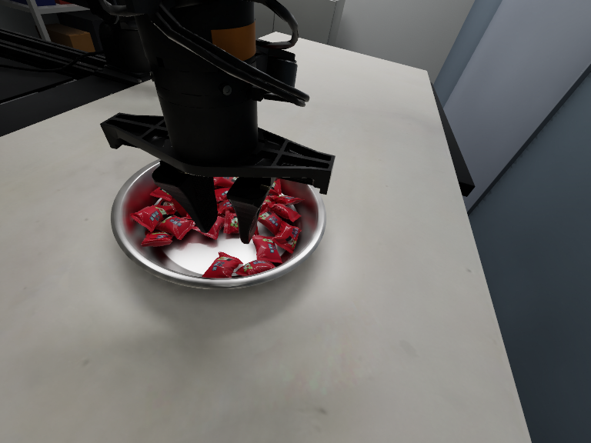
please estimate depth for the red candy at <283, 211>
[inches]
approximately 13 inches
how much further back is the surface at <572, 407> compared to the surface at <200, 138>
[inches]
approximately 12 inches
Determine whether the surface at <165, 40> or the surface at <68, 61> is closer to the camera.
the surface at <165, 40>
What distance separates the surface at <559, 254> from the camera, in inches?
approximately 23 inches
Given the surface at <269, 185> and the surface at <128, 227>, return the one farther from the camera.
the surface at <128, 227>
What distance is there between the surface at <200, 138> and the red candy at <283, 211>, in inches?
approximately 8 inches
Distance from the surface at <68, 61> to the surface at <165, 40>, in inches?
approximately 30 inches
